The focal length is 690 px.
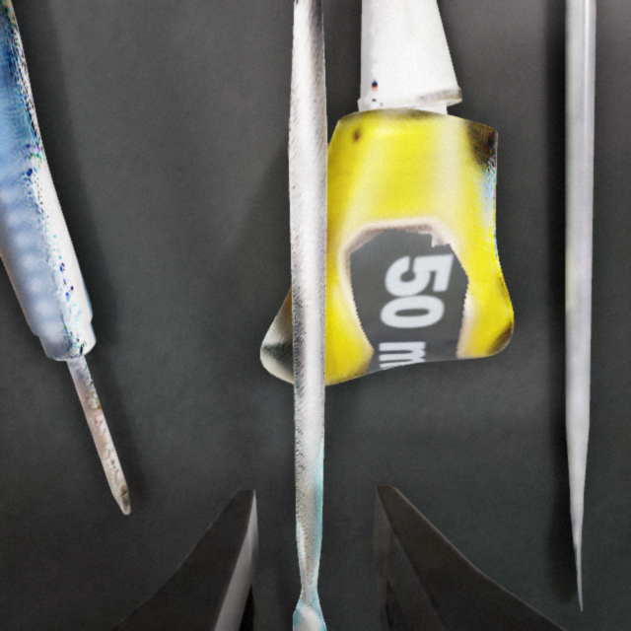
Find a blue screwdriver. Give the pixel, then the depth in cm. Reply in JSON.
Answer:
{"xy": [24, 237], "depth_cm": 10.4}

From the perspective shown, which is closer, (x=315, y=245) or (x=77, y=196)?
(x=315, y=245)

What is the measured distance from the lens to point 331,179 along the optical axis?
3.85 inches

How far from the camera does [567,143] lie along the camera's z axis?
0.362 ft

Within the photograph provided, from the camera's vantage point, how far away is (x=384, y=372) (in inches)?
5.14

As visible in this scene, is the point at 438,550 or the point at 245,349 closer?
the point at 438,550

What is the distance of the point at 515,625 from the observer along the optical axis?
0.07 meters

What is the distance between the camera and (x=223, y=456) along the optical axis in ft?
0.45

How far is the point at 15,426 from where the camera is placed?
0.13 meters

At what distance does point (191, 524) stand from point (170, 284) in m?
0.05

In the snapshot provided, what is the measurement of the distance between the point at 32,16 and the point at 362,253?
0.199ft

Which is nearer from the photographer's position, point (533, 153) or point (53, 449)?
point (533, 153)

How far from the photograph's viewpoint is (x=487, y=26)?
0.347 feet

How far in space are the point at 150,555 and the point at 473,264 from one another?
0.313ft

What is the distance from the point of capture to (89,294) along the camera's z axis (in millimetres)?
122

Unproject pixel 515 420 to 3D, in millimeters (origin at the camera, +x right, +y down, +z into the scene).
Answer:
(40, 21, 136)

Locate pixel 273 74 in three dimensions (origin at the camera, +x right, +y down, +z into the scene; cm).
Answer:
(-0.7, -3.8, 10.7)

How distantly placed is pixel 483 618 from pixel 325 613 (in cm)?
9.7
